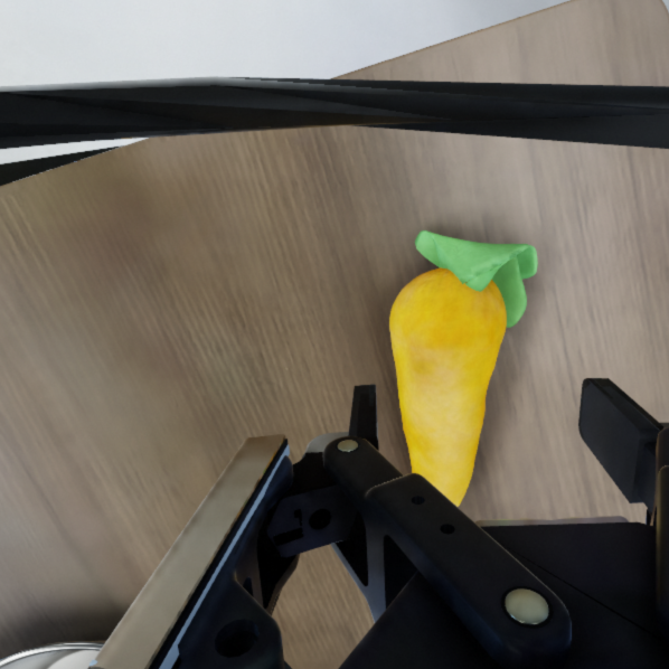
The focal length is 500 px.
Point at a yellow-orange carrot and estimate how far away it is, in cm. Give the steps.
Location: (449, 405)
Endpoints: (391, 342), (491, 374)
Apparent size = √((491 - 391)² + (374 - 342)²) = 105 px
Actual size ≈ 3.8 cm
Depth = focal length × actual size / apparent size = 500 × 3.8 / 105 = 18.1 cm
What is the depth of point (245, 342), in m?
0.210
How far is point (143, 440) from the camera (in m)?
0.221
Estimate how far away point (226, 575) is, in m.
0.080
